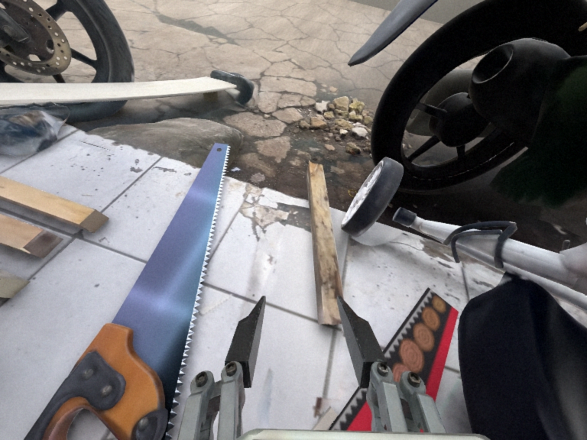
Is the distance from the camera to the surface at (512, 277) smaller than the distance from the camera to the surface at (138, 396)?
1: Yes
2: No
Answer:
1: Yes
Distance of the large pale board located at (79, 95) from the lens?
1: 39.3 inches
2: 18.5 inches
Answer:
2: 18.5 inches
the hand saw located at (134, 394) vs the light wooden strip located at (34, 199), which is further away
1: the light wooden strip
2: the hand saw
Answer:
1: the light wooden strip
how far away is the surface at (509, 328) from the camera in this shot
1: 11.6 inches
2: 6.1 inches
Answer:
2: 6.1 inches
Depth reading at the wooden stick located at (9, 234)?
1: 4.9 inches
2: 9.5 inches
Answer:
2: 9.5 inches
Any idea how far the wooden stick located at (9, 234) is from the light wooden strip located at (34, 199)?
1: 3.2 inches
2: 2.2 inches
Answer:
2: 2.2 inches
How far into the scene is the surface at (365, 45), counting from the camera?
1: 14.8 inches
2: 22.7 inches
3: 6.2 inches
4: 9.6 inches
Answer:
1: 14.8 inches
